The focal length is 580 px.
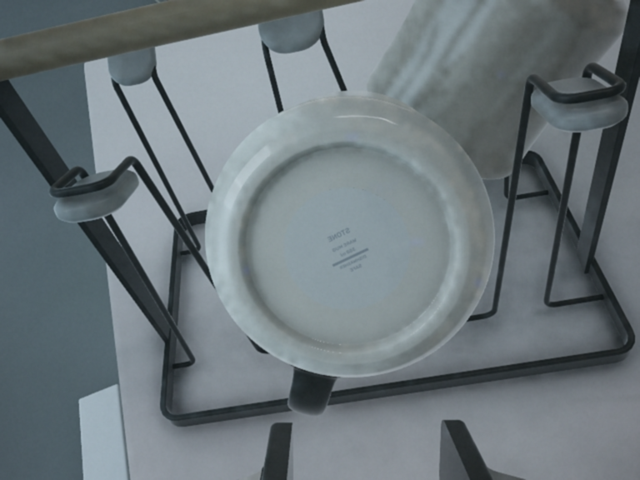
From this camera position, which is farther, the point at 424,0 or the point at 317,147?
the point at 424,0

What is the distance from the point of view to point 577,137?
207 mm

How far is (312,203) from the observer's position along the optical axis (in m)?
0.168

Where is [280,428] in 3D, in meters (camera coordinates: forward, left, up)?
(0.163, 0.011, -0.053)

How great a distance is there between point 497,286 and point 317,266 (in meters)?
0.136

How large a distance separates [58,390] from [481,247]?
3.978ft

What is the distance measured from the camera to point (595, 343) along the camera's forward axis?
0.284 m

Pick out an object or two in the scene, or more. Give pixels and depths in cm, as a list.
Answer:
- white mug (296, 256): 17.2 cm
- black wire rack (82, 203): 17.9 cm

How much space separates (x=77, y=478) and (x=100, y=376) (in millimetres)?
202

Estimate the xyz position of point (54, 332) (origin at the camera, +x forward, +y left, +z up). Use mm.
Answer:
(1281, 585, -205)

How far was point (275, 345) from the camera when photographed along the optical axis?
17.7cm

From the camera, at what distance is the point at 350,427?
0.925 feet

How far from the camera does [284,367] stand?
0.308m

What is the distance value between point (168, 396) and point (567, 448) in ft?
0.636

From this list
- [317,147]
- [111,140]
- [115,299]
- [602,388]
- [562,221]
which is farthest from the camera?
[111,140]

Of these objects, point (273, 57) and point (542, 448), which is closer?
point (542, 448)

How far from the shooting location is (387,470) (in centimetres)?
26.6

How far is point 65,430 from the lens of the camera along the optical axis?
44.38 inches
